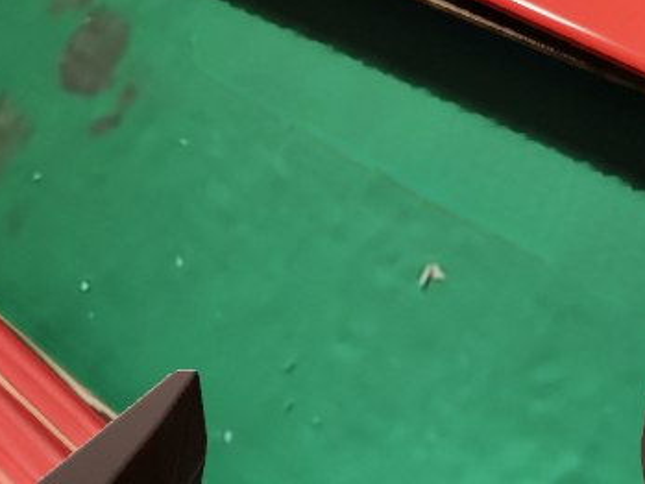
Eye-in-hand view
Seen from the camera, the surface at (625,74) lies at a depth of 212 mm.
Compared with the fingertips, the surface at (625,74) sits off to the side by 49 mm right.
